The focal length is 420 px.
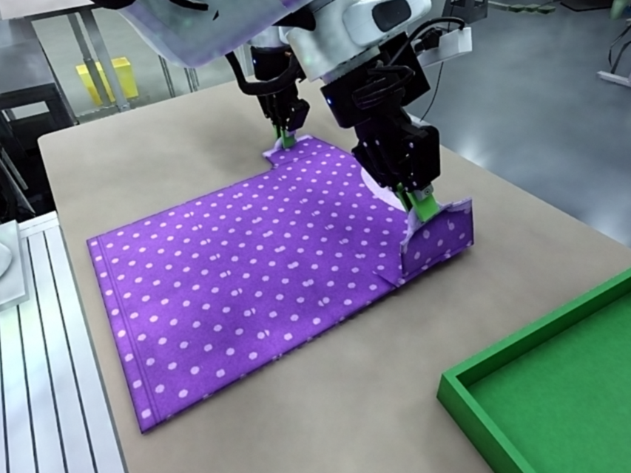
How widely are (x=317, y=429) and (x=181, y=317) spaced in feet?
0.663

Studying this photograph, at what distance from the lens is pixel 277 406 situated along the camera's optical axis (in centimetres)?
40.4

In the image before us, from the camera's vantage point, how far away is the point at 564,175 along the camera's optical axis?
6.851 feet

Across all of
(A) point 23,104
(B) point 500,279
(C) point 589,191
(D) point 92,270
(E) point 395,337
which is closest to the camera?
(E) point 395,337

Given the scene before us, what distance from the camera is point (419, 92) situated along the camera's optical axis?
0.411 meters

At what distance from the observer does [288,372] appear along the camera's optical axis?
1.411ft

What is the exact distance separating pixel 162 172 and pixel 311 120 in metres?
0.305

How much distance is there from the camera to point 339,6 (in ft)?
1.164

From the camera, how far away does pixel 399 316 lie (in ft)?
1.546

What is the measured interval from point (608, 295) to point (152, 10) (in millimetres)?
490

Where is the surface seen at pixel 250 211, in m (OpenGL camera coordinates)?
(-0.096, 0.038, -0.625)

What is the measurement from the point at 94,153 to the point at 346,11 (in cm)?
62.7

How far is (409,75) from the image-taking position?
0.329m

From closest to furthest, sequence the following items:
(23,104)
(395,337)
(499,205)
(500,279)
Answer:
(395,337) → (500,279) → (499,205) → (23,104)

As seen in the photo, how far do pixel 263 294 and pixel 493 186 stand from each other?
1.267ft

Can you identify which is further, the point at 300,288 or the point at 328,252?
the point at 328,252

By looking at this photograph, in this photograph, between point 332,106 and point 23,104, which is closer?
point 332,106

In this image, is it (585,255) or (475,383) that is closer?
(475,383)

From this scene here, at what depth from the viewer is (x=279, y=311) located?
0.482m

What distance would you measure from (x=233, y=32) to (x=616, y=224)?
202.2 cm

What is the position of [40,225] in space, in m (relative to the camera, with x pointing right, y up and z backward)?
(-0.565, 0.022, -0.871)

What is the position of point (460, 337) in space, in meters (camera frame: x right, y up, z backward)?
(0.153, -0.107, -0.446)

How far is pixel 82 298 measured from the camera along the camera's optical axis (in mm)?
525
